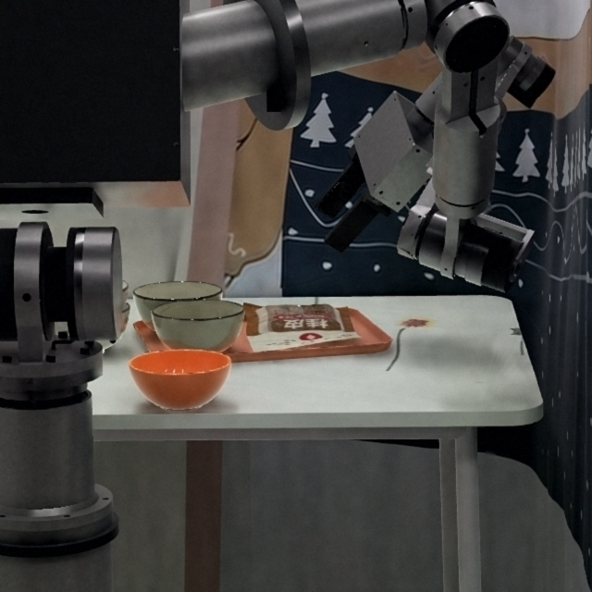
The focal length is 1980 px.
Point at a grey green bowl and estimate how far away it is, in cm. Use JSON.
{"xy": [215, 326], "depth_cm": 236.5}
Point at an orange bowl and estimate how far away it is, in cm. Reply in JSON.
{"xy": [178, 373], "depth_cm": 224.5}
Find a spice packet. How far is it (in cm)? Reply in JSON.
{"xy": [306, 325], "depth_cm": 250.6}
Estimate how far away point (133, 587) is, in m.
2.873
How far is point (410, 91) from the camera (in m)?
2.711
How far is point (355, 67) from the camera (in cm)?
269.9
